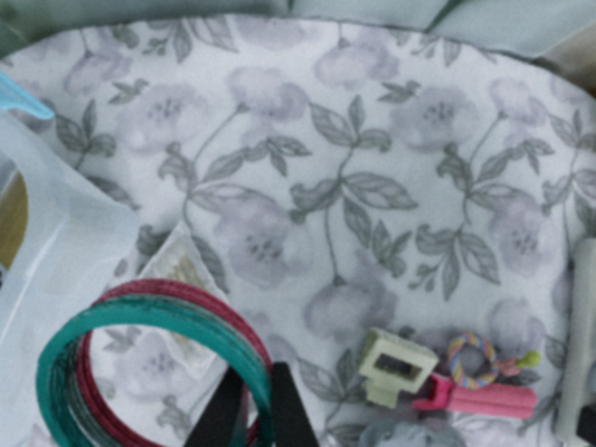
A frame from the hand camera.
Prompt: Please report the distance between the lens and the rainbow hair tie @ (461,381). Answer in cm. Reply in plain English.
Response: In camera coordinates, the rainbow hair tie @ (461,381) has a depth of 27.1 cm.

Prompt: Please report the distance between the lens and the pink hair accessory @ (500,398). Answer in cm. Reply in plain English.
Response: In this image, the depth of the pink hair accessory @ (500,398) is roughly 28.0 cm.

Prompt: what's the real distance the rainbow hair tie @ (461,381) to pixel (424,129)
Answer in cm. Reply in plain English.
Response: The 3D distance between the rainbow hair tie @ (461,381) and pixel (424,129) comes to 19.6 cm.

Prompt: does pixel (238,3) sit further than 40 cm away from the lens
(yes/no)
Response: No.

